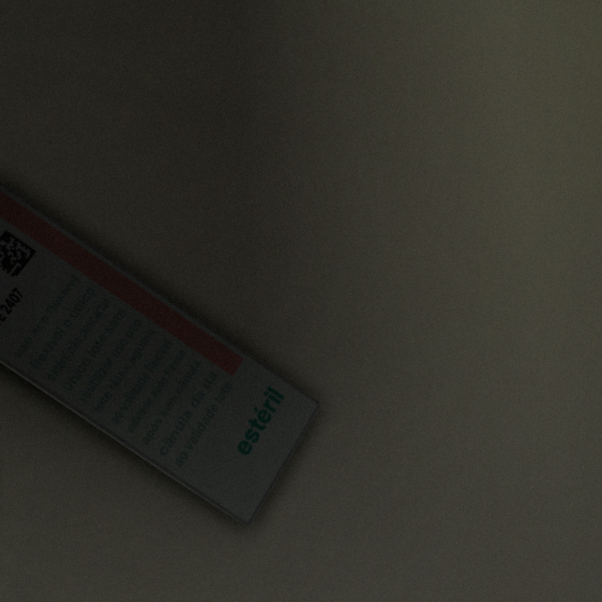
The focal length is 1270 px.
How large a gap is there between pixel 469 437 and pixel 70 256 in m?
0.114

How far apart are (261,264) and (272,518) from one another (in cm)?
6.6

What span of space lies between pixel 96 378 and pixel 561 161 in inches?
6.29

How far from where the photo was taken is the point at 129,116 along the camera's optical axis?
33.4cm

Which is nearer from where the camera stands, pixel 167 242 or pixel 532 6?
pixel 167 242

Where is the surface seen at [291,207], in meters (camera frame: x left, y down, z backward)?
(0.003, -0.025, -0.341)

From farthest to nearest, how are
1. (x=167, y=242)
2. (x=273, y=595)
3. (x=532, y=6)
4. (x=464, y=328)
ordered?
(x=532, y=6) → (x=464, y=328) → (x=167, y=242) → (x=273, y=595)

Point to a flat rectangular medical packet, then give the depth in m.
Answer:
[70, 315], 0.300 m

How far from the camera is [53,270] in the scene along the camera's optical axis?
0.994 feet

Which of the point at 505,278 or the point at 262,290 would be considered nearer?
the point at 262,290

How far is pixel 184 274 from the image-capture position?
323 millimetres

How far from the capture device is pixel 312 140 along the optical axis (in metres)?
0.350

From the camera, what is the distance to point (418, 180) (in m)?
0.357

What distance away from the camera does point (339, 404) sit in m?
0.326

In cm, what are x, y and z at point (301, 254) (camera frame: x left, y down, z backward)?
(0.0, -1.2, -33.7)

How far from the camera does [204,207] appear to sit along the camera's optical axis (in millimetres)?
332

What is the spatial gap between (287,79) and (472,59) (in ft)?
0.201

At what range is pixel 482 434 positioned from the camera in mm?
336
